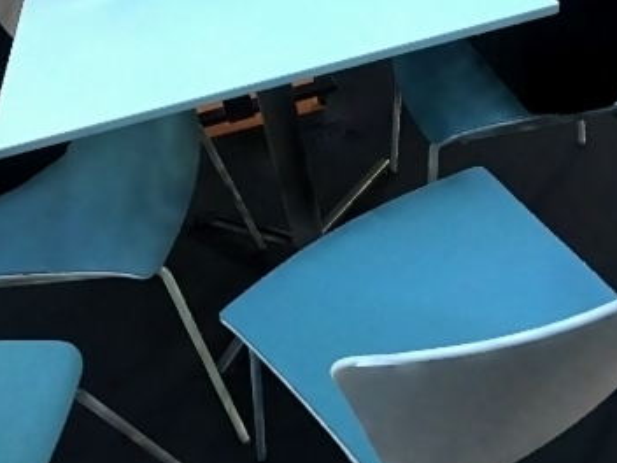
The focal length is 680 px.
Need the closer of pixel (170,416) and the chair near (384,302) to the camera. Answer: The chair near (384,302)
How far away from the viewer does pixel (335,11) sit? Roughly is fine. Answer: 0.95 meters
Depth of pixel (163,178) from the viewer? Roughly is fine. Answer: 1.16 meters
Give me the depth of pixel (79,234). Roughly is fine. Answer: 1.10 meters
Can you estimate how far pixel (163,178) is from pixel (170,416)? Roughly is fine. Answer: 0.53 meters
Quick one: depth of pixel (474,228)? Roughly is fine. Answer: 0.96 meters
